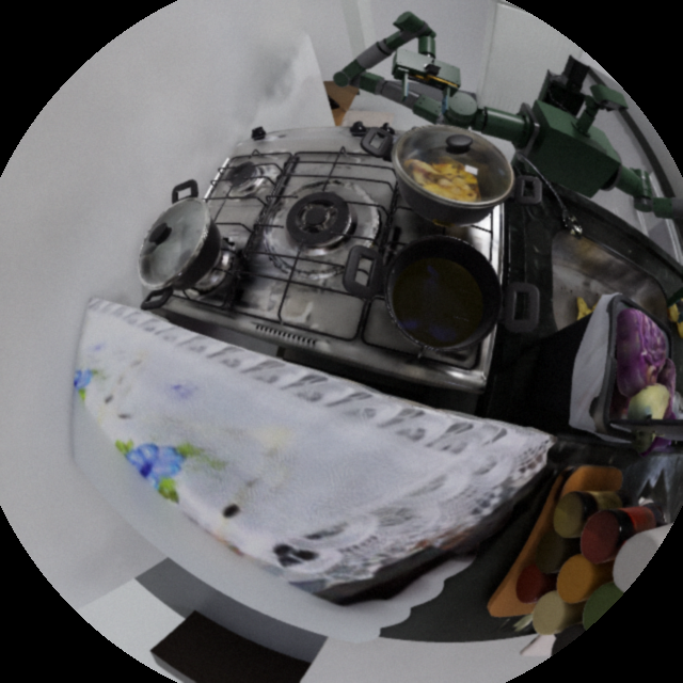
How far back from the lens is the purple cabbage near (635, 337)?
~17.1 centimeters
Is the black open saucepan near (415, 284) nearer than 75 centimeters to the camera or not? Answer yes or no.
yes
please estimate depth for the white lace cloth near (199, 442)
~25.8 centimeters
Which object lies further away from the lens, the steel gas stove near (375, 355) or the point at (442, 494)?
the steel gas stove near (375, 355)
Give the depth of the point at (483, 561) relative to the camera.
~18.5 centimeters
